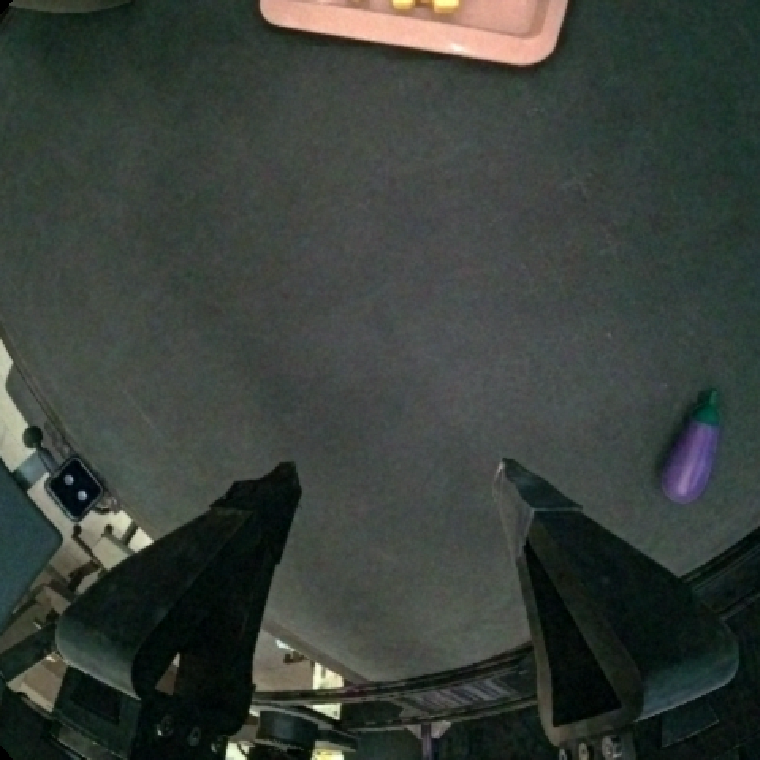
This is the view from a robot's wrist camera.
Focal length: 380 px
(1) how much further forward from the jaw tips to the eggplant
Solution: about 2.2 inches
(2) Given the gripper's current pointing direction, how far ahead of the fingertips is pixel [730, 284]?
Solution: about 4.0 inches
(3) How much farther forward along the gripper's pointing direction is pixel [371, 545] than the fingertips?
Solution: about 2.8 inches
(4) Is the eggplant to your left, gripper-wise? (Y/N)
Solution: N
